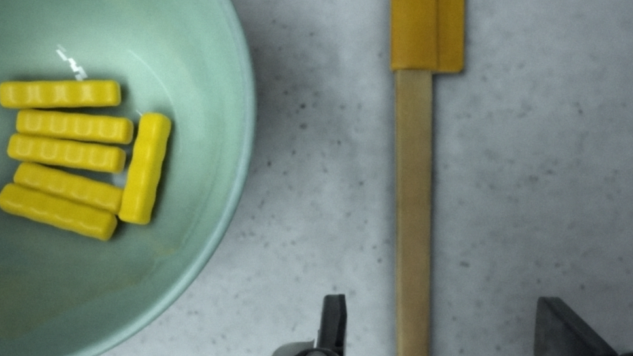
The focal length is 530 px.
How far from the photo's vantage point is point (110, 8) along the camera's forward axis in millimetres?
231

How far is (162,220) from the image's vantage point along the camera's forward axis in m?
0.237

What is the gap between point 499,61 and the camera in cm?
25.2

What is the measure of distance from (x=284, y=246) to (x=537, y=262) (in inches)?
4.59

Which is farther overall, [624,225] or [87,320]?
[624,225]

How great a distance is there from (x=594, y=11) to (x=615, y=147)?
6.6cm

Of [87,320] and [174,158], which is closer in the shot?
[87,320]

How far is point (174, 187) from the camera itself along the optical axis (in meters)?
0.242

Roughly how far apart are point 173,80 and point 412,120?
111 millimetres

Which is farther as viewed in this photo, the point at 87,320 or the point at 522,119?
the point at 522,119

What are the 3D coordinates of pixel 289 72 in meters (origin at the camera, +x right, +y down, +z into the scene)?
(-0.013, -0.051, 0.256)

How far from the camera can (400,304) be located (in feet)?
0.777

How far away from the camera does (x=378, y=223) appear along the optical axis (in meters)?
0.248

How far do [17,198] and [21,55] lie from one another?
0.215 feet

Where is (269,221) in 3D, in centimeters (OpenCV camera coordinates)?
(-2.2, 2.1, 25.0)

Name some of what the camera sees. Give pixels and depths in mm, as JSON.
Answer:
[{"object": "spatula", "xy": [430, 45], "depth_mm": 245}]

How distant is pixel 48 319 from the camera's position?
0.645 ft

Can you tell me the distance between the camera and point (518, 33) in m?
0.253
